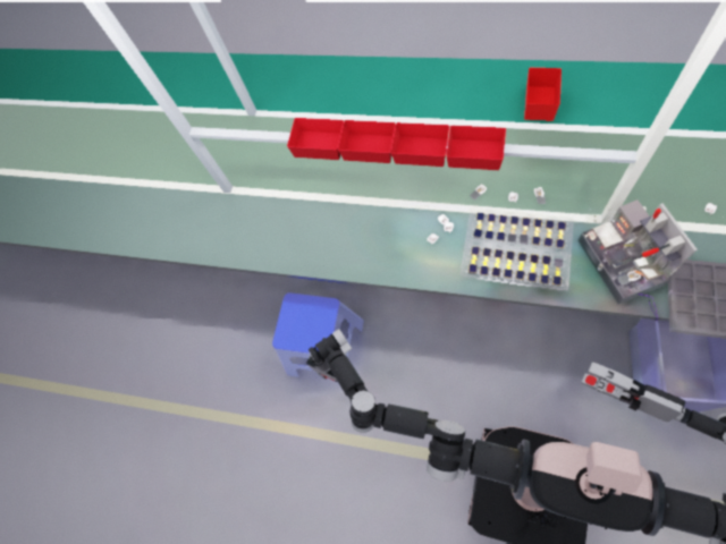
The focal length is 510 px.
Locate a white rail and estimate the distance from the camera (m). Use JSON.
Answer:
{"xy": [340, 198], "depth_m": 2.466}

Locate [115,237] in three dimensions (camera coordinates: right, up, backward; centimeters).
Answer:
(-124.7, 17.4, -257.4)

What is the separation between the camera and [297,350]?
2.50 m

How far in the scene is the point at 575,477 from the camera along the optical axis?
4.502ft

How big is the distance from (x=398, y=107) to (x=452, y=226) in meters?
0.75

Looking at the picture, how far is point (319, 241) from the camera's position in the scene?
2393 mm

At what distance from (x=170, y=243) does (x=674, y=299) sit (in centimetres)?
224.6

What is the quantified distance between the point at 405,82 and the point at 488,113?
0.48 m

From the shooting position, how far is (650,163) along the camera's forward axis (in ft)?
7.55

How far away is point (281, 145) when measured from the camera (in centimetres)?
264.9

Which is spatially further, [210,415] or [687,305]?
[210,415]

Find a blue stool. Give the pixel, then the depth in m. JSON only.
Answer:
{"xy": [322, 321], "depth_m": 2.540}

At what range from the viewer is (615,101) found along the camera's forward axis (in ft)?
8.07

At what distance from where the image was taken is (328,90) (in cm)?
275.1

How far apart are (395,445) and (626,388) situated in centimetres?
142.8

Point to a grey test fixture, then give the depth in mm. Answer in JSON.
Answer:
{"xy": [614, 244], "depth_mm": 2092}

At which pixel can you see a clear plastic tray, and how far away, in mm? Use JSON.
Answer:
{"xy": [557, 264], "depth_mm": 2170}

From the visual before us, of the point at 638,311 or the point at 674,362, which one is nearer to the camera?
the point at 638,311

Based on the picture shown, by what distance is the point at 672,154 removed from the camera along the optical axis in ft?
7.56

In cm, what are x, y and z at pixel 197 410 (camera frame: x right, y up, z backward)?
(-94.6, -79.6, -293.2)

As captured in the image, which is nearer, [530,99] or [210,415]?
[530,99]
